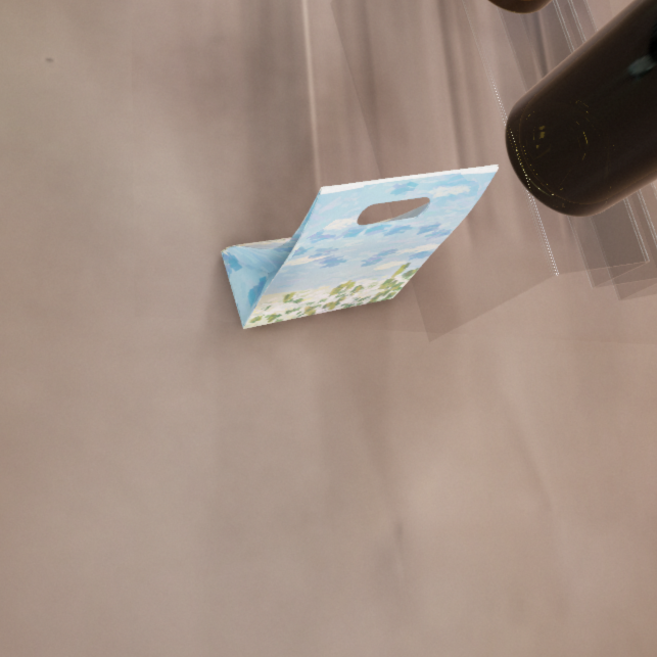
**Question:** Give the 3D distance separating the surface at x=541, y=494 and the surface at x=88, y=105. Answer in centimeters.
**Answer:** Best guess: 42 centimetres.

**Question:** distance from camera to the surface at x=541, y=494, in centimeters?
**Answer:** I'd estimate 67 centimetres.

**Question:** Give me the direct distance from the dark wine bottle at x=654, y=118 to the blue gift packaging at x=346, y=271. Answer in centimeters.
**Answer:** Straight line: 21 centimetres.

